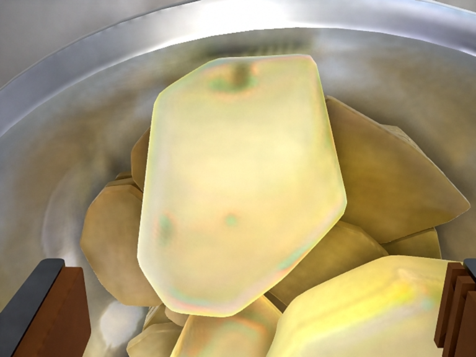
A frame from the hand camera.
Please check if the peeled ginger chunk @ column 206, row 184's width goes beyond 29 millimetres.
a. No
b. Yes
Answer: b. Yes
